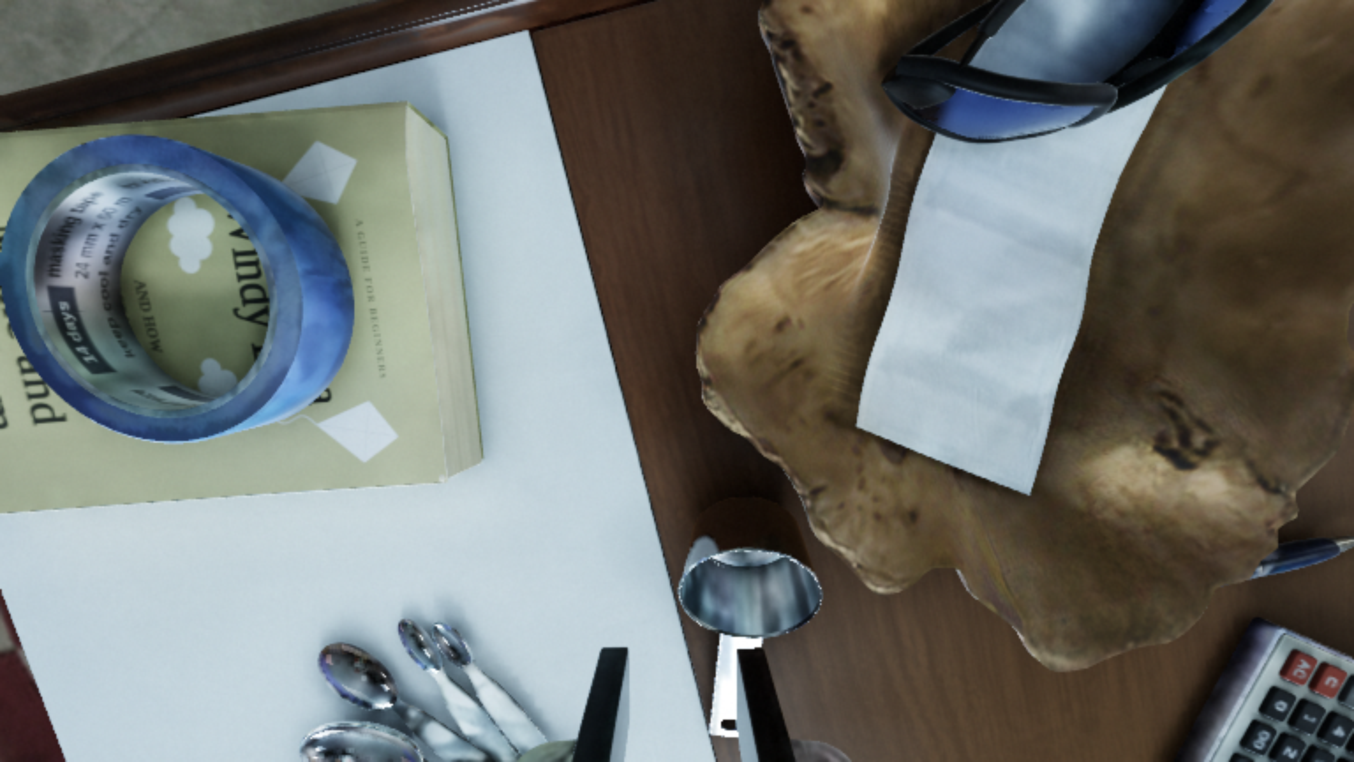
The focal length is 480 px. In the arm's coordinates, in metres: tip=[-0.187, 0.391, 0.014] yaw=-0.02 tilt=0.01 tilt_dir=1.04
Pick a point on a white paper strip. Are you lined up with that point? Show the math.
White paper strip: at (1016, 237)
Going straight down, the gripper lands at: (678, 537)
Error right in the image: about 0.134 m
Error up in the image: about 0.131 m
Image right, in the arm's axes = (cos(yaw), sin(yaw)) = (cos(-0.02), sin(-0.02)) = (1.000, -0.020)
Image up, in the arm's axes = (-sin(yaw), cos(yaw)) = (0.020, 1.000)
Move = error right * image right + error up * image up = 0.134 * (1.000, -0.020) + 0.131 * (0.020, 1.000) = (0.137, 0.128) m
Target = tip + move = (-0.187, 0.391) + (0.137, 0.128) = (-0.050, 0.519) m
Distance to move = sqrt(0.137^2 + 0.128^2) = 0.187 m
Lined up (within 0.02 m)? 0.187 >= 0.02, so no
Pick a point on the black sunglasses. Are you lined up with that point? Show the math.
Black sunglasses: at (926, 90)
Going straight down, the gripper lands at: (678, 537)
Error right in the image: about 0.081 m
Error up in the image: about 0.172 m
Image right, in the arm's axes = (cos(yaw), sin(yaw)) = (cos(-0.02), sin(-0.02)) = (1.000, -0.020)
Image up, in the arm's axes = (-sin(yaw), cos(yaw)) = (0.020, 1.000)
Move = error right * image right + error up * image up = 0.081 * (1.000, -0.020) + 0.172 * (0.020, 1.000) = (0.084, 0.170) m
Target = tip + move = (-0.187, 0.391) + (0.084, 0.170) = (-0.103, 0.561) m
Distance to move = sqrt(0.084^2 + 0.170^2) = 0.190 m
Lined up (within 0.02 m)? 0.190 >= 0.02, so no
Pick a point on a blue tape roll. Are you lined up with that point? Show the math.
Blue tape roll: at (99, 366)
Going straight down, the gripper lands at: (678, 537)
Error right in the image: about -0.193 m
Error up in the image: about 0.080 m
Image right, in the arm's axes = (cos(yaw), sin(yaw)) = (cos(-0.02), sin(-0.02)) = (1.000, -0.020)
Image up, in the arm's axes = (-sin(yaw), cos(yaw)) = (0.020, 1.000)
Move = error right * image right + error up * image up = -0.193 * (1.000, -0.020) + 0.080 * (0.020, 1.000) = (-0.191, 0.084) m
Target = tip + move = (-0.187, 0.391) + (-0.191, 0.084) = (-0.378, 0.475) m
Distance to move = sqrt((-0.191)^2 + 0.084^2) = 0.209 m
Lined up (within 0.02 m)? 0.209 >= 0.02, so no
